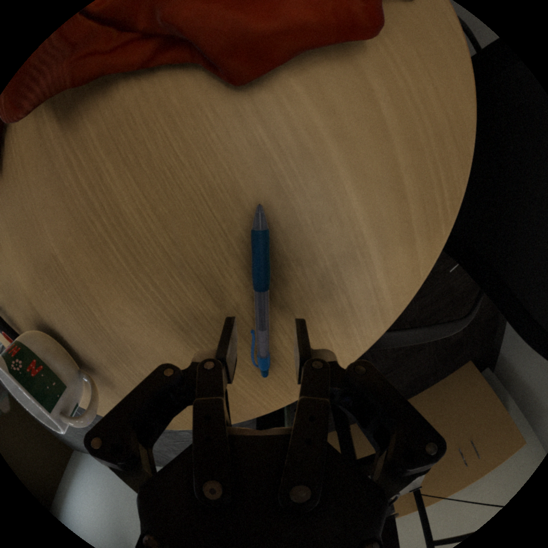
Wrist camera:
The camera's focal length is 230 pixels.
Move the end effector until it points at the blue pen located at (263, 349) — how far in each direction, sideways and vertical? Tell me briefly.

About 0.1 inches to the left and 1.0 inches down.

Estimate how much forward motion is left before the fingertips come level with the blue pen located at (263, 349). Answer in a sentence.

It's 0.3 inches.

Left or right: which way must the jaws travel to line up with point (464, 257)? Tell me briefly.

Hmm, right.

As viewed from the wrist camera, by how much is point (294, 309) above or below the gripper's line? Answer in a sentence.

It's 0.1 inches up.

By how much should the gripper move forward to bring its tips level with point (464, 257)? Tell me briefly.

About 7.8 inches.

Which direction and how far sideways to align the fingertips with point (294, 309)? Tell me briefly.

For point (294, 309): 0.8 inches to the right.

Shift the hand to face point (154, 92): how much over and up or down? Answer in a sentence.

Adjust 2.7 inches to the left and 6.0 inches up.

What forward advance puts the fingertips level with point (294, 309)? Tell me briefly.

0.7 inches forward.

